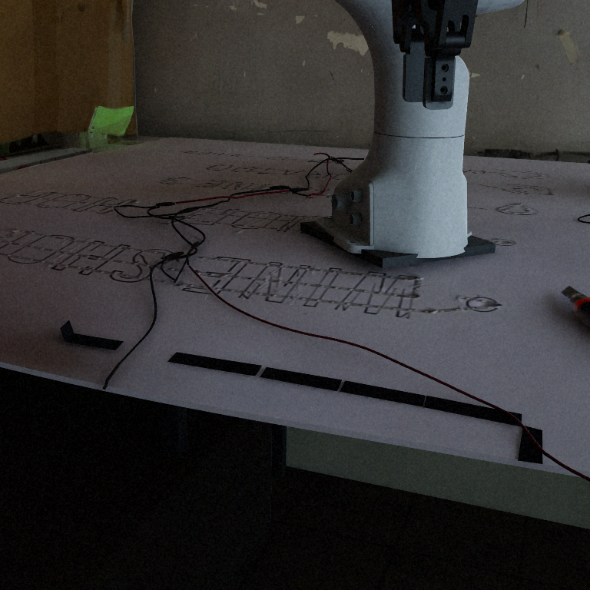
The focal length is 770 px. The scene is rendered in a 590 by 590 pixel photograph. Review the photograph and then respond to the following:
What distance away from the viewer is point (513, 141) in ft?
5.92

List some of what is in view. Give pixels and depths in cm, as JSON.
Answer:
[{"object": "orange black utility knife", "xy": [578, 299], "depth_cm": 80.0}, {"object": "black strip", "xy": [217, 362], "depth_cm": 75.6}]

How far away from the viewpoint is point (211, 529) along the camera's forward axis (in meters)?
1.65

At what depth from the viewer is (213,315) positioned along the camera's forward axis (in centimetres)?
84.8

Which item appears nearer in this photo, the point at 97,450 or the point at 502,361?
the point at 502,361

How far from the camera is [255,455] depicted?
184.6cm

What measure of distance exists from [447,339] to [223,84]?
1411mm

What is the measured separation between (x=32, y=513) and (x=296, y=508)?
867 mm

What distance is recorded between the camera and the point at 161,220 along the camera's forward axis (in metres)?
1.12

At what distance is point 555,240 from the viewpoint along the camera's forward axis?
103.5 centimetres

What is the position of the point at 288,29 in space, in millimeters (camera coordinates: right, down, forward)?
(-16, -657, 1907)

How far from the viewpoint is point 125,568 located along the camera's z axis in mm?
1314

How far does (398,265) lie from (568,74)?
1052 mm

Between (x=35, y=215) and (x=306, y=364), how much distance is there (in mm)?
586

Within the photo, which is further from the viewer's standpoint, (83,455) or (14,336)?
(83,455)

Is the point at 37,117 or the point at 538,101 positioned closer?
the point at 37,117

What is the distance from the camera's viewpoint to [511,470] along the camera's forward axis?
6.743 ft

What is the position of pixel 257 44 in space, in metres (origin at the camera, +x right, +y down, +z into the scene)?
(-0.094, -0.633, 1.946)
